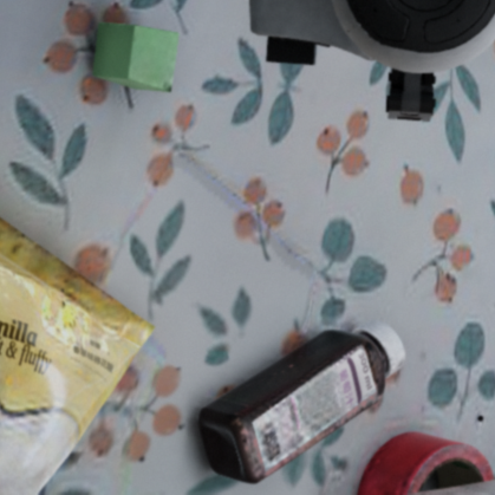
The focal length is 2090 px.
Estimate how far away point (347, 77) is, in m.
1.454
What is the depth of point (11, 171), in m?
1.280
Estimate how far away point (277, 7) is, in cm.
106.5
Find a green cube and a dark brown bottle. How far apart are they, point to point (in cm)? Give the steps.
Green cube: pixel (148, 64), depth ~ 129.2 cm
Dark brown bottle: pixel (239, 448), depth ~ 136.9 cm
Difference across the image ~ 25.3 cm
Depth difference = 136.9 - 129.2 = 7.7 cm
Total distance = sqrt(difference across the image**2 + depth difference**2) = sqrt(25.3**2 + 7.7**2) = 26.4 cm
